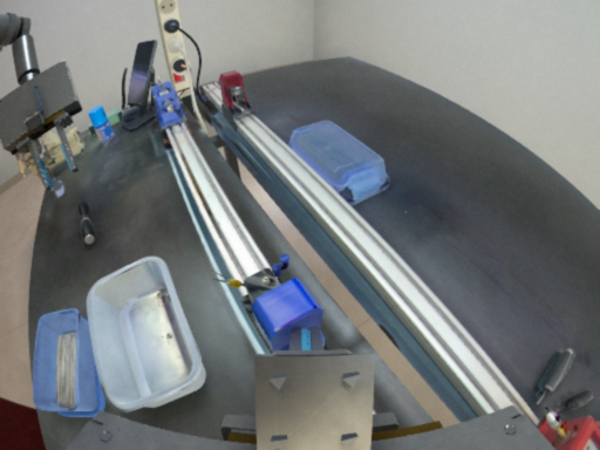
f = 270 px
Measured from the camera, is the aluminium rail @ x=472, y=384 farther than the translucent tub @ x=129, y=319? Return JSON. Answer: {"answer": false}
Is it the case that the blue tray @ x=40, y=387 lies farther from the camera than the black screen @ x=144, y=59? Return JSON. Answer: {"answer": false}
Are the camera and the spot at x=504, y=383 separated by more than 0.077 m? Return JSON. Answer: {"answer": true}
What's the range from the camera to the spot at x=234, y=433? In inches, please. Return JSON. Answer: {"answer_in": 2.7}
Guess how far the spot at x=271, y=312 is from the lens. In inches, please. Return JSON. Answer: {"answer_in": 5.9}
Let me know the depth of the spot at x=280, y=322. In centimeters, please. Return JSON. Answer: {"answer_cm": 14.6}
